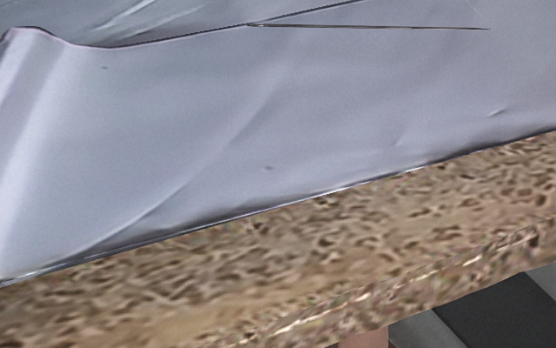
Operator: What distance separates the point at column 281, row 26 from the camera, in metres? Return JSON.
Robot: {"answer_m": 1.56}
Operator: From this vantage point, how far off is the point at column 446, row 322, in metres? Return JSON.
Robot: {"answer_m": 2.42}
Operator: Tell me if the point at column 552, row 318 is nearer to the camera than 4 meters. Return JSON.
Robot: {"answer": true}
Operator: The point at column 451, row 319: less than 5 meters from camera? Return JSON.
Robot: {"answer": true}
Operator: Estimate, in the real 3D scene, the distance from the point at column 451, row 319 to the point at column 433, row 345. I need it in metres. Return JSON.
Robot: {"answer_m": 0.04}
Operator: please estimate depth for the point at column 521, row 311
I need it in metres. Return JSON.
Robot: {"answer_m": 2.43}
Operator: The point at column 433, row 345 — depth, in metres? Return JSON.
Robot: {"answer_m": 2.40}
